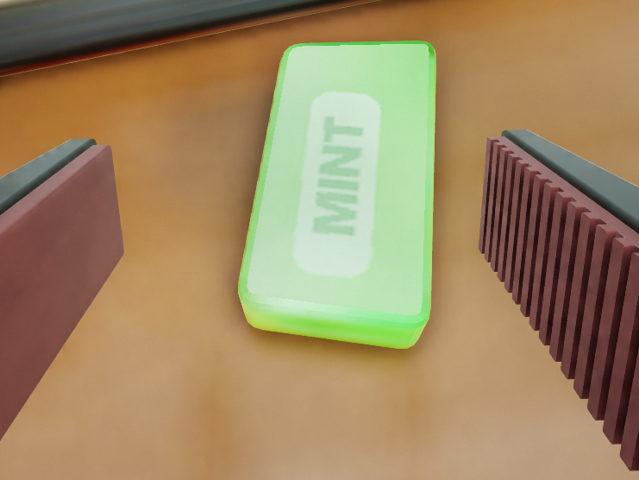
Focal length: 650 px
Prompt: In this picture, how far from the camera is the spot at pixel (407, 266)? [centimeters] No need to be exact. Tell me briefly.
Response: That's 16 centimetres.

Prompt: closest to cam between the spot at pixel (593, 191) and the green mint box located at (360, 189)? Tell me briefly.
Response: The spot at pixel (593, 191) is nearer.

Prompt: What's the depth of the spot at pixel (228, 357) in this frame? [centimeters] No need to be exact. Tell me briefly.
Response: Somewhere near 17 centimetres.

